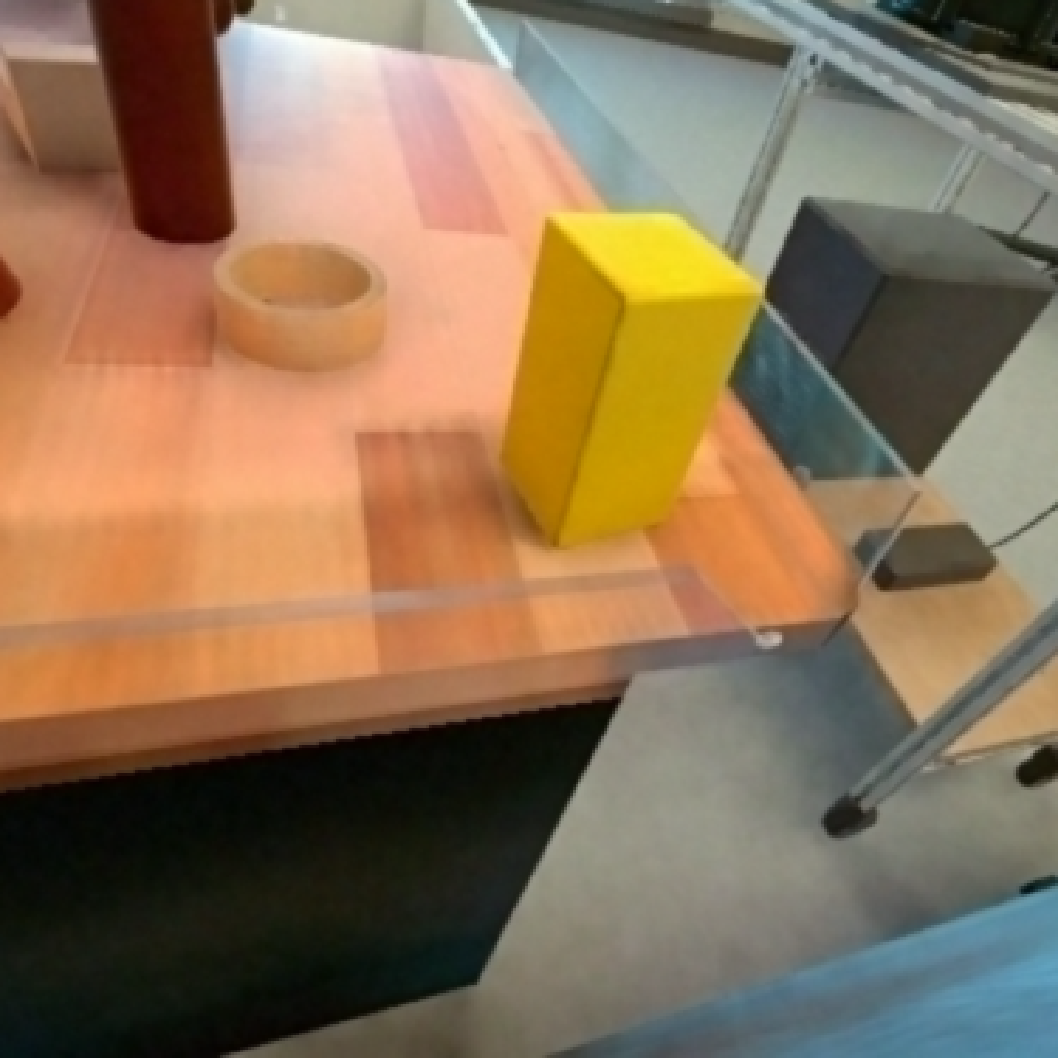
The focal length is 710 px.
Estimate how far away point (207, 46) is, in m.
0.18
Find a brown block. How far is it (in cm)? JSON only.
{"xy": [190, 196], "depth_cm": 19.3}
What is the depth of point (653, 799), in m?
0.68
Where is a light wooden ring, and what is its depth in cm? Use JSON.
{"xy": [354, 334], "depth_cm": 17.2}
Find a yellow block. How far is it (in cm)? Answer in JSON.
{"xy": [636, 373], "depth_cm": 12.1}
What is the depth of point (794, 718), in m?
0.78
